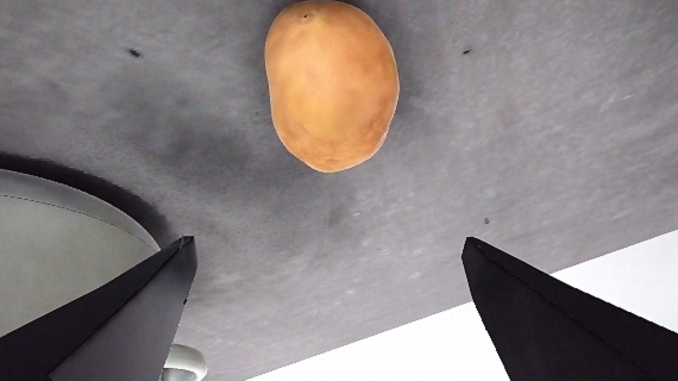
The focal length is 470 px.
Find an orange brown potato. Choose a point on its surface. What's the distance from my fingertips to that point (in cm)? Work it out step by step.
Where the fingertips would meet: pixel (330, 241), depth ~ 15.2 cm
Orange brown potato: pixel (307, 41), depth ~ 18.7 cm
Forward = object depth - fingertip depth = 18.7 - 15.2 = 3.5 cm
Right of the fingertips ~ -0.8 cm
Down from the fingertips ~ -7.8 cm
Straight-line distance = sqrt(forward**2 + right**2 + down**2) = sqrt(3.5**2 + (-0.8)**2 + (-7.8)**2) = 8.6 cm
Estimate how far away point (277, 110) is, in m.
0.215
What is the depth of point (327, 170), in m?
0.246
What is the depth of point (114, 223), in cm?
26.4
